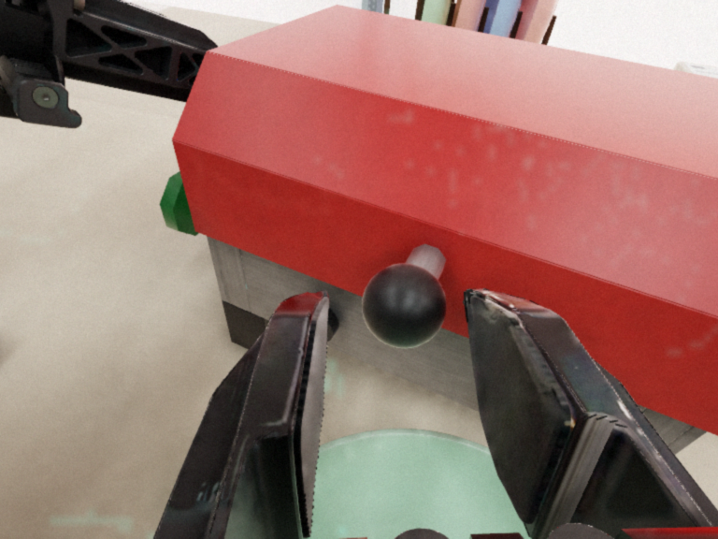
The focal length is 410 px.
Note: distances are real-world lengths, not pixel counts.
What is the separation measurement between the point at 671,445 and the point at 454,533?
0.257 feet

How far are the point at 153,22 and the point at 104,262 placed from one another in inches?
6.34

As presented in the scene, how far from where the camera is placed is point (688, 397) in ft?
0.368

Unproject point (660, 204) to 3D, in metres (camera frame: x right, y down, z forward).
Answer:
(0.074, -0.016, 0.101)

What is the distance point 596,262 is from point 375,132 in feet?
0.227

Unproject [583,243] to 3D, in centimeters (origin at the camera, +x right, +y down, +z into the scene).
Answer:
(5.7, -0.7, 10.4)

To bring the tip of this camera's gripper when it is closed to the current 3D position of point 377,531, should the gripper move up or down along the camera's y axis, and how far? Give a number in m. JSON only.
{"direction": "down", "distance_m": 0.088}

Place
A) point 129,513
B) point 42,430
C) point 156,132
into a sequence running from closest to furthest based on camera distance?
point 129,513 → point 42,430 → point 156,132

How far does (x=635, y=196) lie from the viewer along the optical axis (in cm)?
10.2

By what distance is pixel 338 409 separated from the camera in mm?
200

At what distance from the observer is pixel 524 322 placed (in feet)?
0.236

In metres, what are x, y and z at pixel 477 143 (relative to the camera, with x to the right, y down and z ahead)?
(0.033, -0.035, 0.114)

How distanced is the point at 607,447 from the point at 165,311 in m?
0.231

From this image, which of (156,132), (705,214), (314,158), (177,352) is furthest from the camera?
(156,132)

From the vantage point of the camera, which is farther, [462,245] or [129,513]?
[129,513]

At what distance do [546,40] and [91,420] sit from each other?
529mm

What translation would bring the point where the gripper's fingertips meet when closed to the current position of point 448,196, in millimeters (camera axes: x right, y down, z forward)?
(15, -27, 9)

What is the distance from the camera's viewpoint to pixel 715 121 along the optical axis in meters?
0.126

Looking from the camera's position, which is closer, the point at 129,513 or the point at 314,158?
the point at 314,158

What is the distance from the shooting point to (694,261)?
9.8cm

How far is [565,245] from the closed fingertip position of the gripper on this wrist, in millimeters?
45

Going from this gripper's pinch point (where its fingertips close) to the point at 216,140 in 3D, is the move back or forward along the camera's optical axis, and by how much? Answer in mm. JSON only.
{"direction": "forward", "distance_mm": 30}

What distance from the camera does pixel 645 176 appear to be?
4.03 inches

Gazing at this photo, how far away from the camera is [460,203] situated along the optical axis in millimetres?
113

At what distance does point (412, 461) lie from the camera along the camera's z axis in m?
0.143

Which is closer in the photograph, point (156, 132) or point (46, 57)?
point (46, 57)

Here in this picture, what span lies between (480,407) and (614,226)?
0.057 meters
